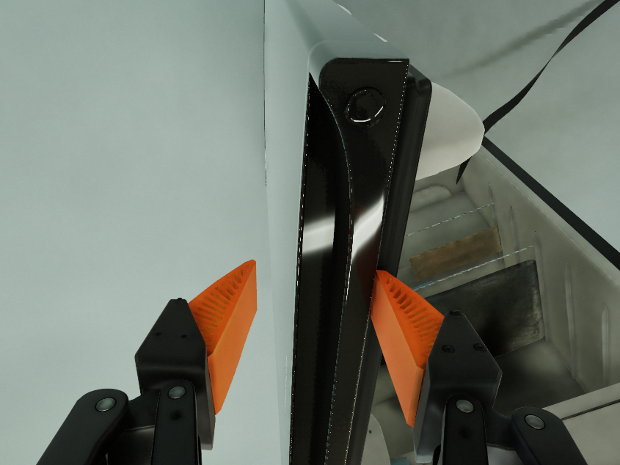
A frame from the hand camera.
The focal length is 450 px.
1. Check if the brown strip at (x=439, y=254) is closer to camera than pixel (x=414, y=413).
no
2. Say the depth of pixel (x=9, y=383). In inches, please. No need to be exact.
54in
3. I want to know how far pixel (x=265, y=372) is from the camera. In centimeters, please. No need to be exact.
146cm
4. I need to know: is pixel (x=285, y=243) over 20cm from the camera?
yes
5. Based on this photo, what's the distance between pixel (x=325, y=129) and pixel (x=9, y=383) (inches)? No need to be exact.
62in
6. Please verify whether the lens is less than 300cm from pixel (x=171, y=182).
yes
